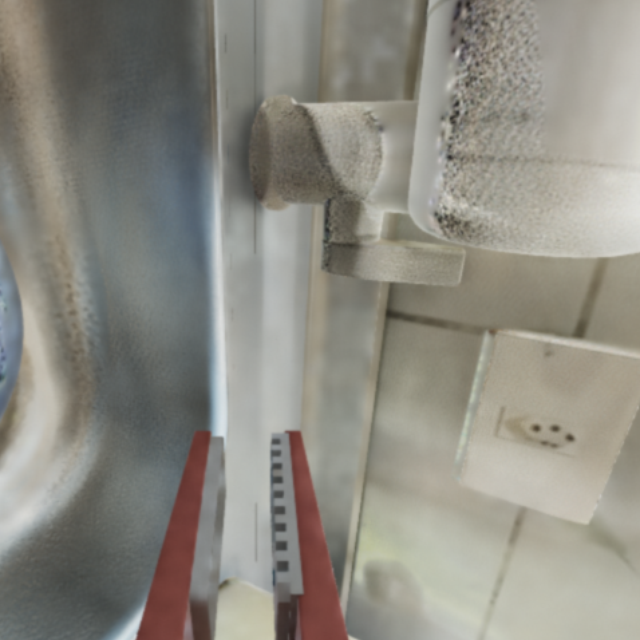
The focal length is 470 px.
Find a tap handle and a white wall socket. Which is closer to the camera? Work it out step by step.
Tap handle: at (336, 257), depth ≈ 23.1 cm
White wall socket: at (554, 450), depth ≈ 28.8 cm
Depths: 23.1 < 28.8
Answer: tap handle
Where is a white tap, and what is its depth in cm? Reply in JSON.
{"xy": [564, 47], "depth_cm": 13.1}
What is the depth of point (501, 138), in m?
0.147
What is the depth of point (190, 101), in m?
0.198
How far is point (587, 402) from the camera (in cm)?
26.8
